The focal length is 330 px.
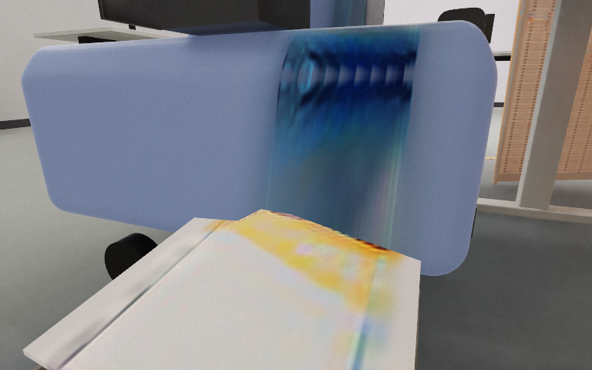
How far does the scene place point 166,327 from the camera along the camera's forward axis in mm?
209

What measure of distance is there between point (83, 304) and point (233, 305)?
0.115m

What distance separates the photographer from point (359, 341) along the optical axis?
0.598ft

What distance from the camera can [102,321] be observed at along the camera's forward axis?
0.727 ft

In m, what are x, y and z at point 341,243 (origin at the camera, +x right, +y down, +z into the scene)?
(0.037, 0.048, 0.272)

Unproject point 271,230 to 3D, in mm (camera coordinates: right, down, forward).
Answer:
(-23, 42, 306)

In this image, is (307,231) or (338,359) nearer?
(338,359)

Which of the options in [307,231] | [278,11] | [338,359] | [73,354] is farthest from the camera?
[278,11]

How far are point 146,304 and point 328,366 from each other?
0.137 meters

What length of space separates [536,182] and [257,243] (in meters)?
1.073

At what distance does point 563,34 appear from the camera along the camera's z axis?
35.43 inches

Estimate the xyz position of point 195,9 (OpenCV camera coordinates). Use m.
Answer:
(-0.115, -0.201, 0.377)

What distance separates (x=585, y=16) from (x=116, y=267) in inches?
51.64

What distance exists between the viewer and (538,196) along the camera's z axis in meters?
1.030

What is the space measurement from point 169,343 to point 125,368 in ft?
0.082

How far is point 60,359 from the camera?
0.196 metres

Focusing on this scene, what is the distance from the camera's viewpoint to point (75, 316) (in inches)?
9.03

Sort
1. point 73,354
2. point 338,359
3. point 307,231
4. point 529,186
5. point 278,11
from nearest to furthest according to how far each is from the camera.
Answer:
1. point 338,359
2. point 73,354
3. point 307,231
4. point 278,11
5. point 529,186

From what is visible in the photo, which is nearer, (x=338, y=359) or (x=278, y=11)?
(x=338, y=359)

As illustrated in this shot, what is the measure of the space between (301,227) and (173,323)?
13.5 cm

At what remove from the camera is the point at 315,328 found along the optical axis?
19.4 centimetres

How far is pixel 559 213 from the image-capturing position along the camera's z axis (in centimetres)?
101.5

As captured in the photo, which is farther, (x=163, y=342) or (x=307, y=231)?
(x=307, y=231)
